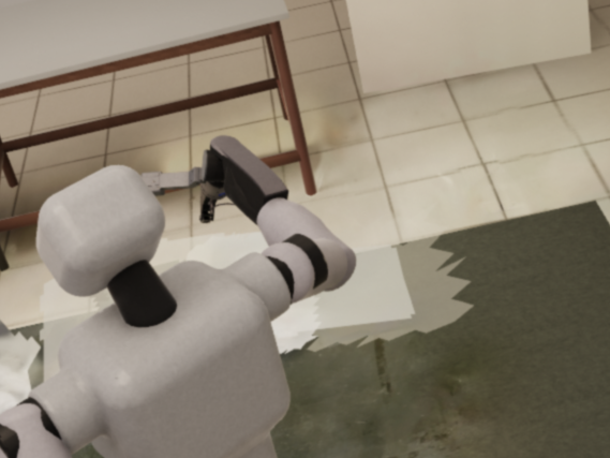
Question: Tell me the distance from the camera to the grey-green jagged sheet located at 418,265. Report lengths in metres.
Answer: 2.51

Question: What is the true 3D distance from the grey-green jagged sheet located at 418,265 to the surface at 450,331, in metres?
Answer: 0.24

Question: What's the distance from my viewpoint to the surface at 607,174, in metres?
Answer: 3.90

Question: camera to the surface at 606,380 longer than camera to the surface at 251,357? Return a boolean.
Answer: true

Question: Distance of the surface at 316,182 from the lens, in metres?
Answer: 4.22

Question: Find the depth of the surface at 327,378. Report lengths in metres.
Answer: 2.27

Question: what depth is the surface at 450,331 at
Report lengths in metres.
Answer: 2.32

